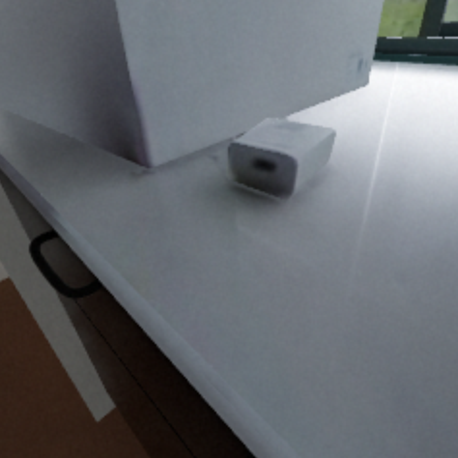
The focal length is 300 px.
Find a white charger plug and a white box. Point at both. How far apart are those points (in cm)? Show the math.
White charger plug: pixel (271, 167), depth ~ 13.6 cm
White box: pixel (68, 43), depth ~ 17.2 cm
Difference across the image ~ 13.8 cm
Depth difference = 17.2 - 13.6 = 3.6 cm
Straight-line distance = sqrt(difference across the image**2 + depth difference**2) = sqrt(13.8**2 + 3.6**2) = 14.3 cm
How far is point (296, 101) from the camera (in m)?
0.275
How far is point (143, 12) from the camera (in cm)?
14.3
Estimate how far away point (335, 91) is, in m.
0.331
